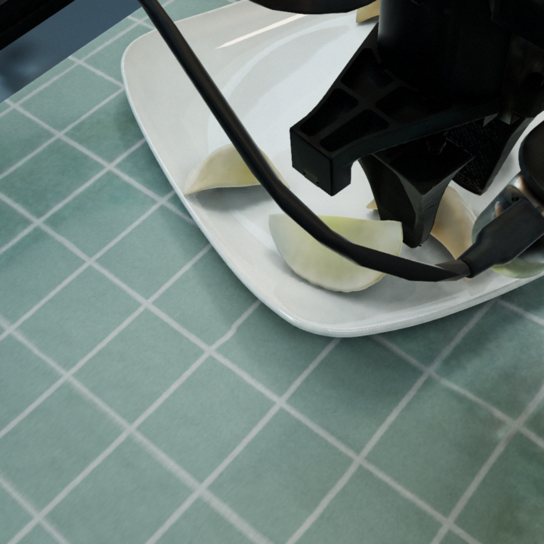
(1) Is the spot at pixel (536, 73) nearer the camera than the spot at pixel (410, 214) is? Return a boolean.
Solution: True
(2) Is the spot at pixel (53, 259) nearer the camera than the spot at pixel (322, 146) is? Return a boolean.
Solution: False
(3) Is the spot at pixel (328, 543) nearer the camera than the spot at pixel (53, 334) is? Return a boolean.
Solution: True
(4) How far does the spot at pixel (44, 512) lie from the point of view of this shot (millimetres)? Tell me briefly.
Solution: Close to 312 mm.
